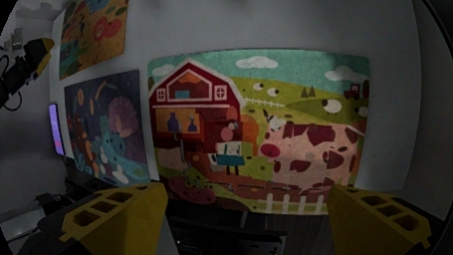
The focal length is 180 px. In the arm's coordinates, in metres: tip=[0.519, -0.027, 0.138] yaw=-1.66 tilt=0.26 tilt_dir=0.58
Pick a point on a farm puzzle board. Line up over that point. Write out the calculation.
Farm puzzle board: pixel (343, 160)
Spot straight below the gripper: (264, 133)
Error right in the picture ≈ 0.110 m
Error up in the picture ≈ -0.032 m
Picture right, in the arm's axes = (cos(yaw), sin(yaw)) = (cos(-1.66), sin(-1.66)) = (-0.089, -0.996)
Picture up, in the arm's axes = (-sin(yaw), cos(yaw)) = (0.996, -0.089)
Move = error right * picture right + error up * picture up = 0.110 * (-0.089, -0.996) + (-0.032) * (0.996, -0.089) = (-0.042, -0.107) m
Target = tip + move = (0.519, -0.027) + (-0.042, -0.107) = (0.477, -0.134) m
Distance to move = sqrt((-0.042)^2 + (-0.107)^2) = 0.115 m
Lined up to begin with (within 0.02 m)? 0.115 >= 0.02, so no
